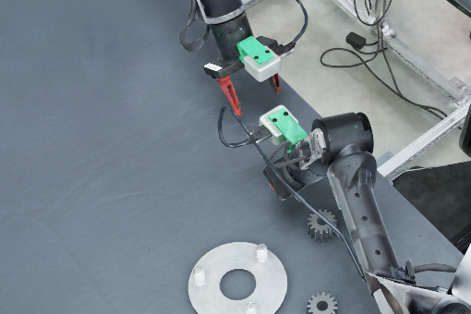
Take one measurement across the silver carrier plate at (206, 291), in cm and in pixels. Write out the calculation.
Actual span ≈ 13.7 cm
Opposite edges: (188, 286), (287, 286)
Span in pixels = 287 - 188 = 99 px
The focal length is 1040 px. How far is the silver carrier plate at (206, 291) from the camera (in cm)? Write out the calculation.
Depth = focal length × actual span / span in pixels = 1040 × 13.7 / 99 = 143.9 cm
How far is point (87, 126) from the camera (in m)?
1.65
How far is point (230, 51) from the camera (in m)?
1.53
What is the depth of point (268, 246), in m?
1.50
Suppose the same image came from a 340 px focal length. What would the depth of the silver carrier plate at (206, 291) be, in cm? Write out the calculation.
Depth = focal length × actual span / span in pixels = 340 × 13.7 / 99 = 47.1 cm
